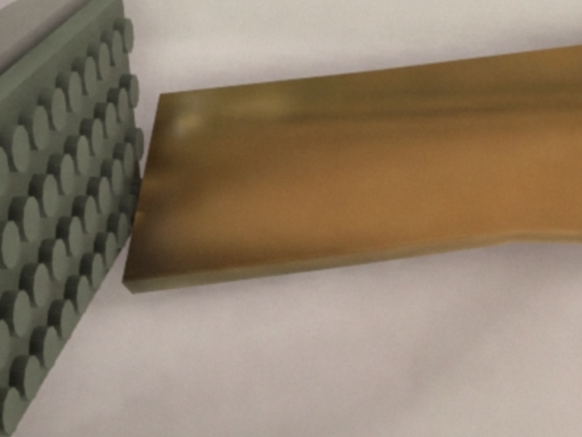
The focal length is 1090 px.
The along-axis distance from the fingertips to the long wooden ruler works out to 0.005 meters.
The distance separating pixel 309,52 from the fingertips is 0.027 meters.
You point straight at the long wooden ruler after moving 0.008 meters right and 0.003 meters down.
